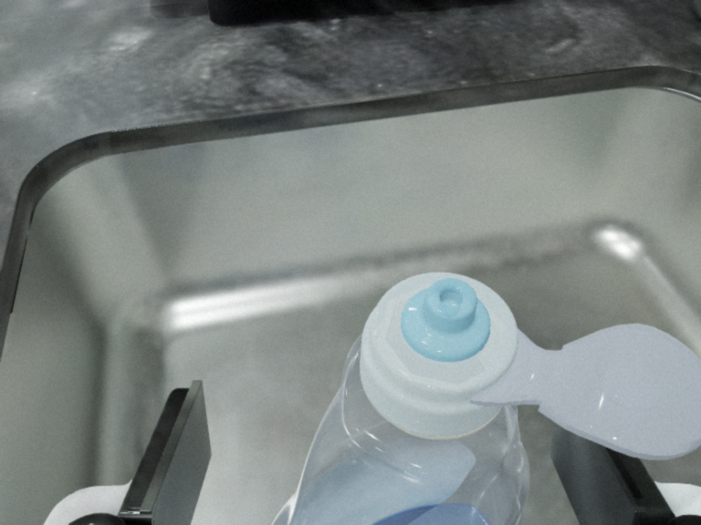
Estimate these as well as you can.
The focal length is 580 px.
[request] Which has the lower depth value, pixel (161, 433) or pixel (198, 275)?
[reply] pixel (161, 433)
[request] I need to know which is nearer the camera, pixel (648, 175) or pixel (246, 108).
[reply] pixel (246, 108)
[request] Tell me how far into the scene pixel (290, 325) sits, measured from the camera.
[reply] 39.8 cm
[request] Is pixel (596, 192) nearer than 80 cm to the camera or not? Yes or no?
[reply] yes
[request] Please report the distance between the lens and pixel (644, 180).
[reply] 41.3 cm
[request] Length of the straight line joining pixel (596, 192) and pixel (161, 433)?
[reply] 39.3 cm
